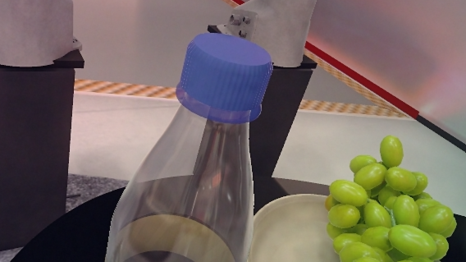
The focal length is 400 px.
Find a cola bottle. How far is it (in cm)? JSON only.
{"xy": [171, 185], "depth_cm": 14.2}
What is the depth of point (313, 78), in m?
1.905
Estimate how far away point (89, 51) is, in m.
1.598
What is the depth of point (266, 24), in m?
0.784
